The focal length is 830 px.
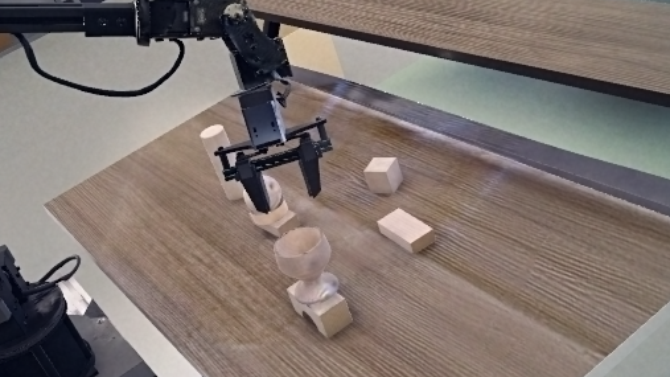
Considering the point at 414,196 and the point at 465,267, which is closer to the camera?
the point at 465,267

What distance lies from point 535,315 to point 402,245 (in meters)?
0.17

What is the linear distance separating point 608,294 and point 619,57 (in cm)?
21.4

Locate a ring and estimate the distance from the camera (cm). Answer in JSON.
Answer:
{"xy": [260, 217], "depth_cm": 92.2}

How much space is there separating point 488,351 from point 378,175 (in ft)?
0.95

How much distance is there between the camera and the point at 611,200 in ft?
2.65

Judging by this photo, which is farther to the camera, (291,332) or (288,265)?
(291,332)

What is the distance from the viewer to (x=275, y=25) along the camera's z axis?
51.86 inches

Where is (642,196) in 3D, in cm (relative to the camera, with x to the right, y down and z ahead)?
(28.6, 0.7, 78.0)

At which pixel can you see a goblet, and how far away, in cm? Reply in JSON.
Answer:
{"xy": [301, 246], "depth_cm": 77.0}

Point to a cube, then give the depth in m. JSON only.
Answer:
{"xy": [386, 169], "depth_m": 0.920}

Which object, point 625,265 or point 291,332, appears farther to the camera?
point 291,332

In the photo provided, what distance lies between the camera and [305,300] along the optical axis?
0.76m

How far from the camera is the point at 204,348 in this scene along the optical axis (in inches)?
31.69

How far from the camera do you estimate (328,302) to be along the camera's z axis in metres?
0.76

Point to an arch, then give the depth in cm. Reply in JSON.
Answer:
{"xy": [323, 316], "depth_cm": 75.1}

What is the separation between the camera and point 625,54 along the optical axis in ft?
2.48

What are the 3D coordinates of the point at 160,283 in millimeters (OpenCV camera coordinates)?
(-195, 106, 922)

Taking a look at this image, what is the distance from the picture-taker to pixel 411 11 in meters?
1.00

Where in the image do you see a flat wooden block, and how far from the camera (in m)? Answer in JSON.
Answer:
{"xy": [403, 228], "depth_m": 0.845}

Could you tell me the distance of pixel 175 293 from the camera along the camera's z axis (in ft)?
2.95

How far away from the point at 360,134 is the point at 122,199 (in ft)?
1.10
